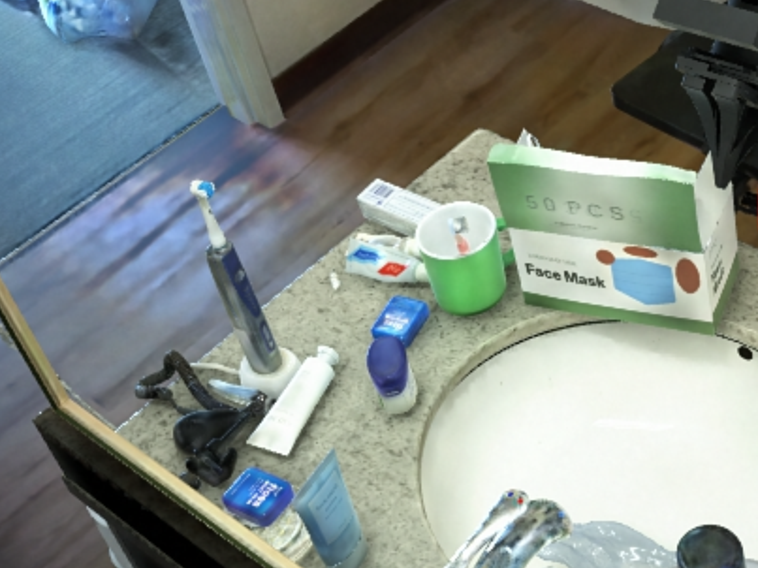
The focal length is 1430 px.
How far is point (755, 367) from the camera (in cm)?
134.4
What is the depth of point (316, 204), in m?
2.850
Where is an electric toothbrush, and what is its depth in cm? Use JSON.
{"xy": [234, 277], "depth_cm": 123.7}
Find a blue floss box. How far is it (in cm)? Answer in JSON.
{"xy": [262, 491], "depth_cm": 121.2}
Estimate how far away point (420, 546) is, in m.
1.180
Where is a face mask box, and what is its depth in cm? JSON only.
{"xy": [597, 268], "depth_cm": 129.6}
